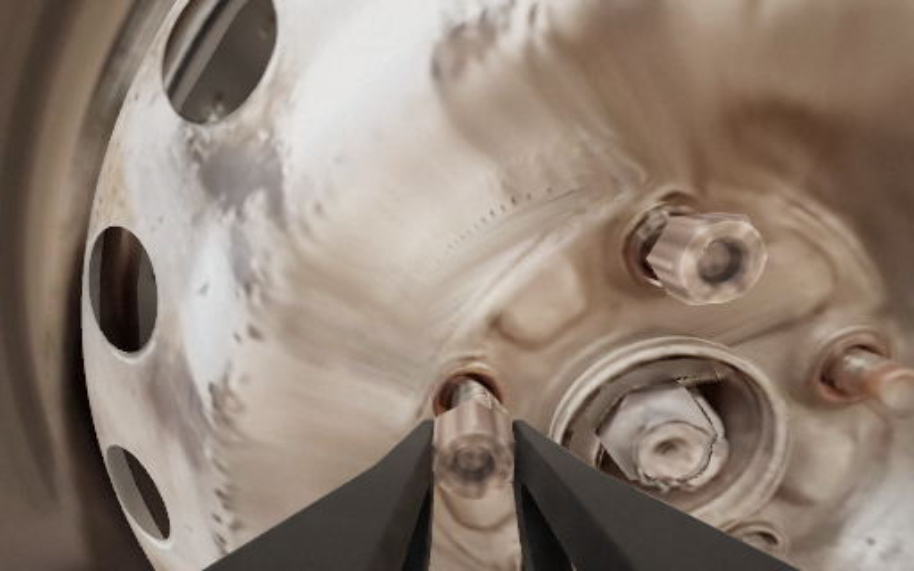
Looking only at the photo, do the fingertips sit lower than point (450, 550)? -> Nope
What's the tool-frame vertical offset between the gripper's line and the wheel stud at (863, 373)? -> 12 millimetres up
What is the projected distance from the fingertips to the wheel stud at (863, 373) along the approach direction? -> Roughly 13 millimetres
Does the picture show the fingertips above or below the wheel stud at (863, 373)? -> Below
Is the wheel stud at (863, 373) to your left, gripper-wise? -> Nope
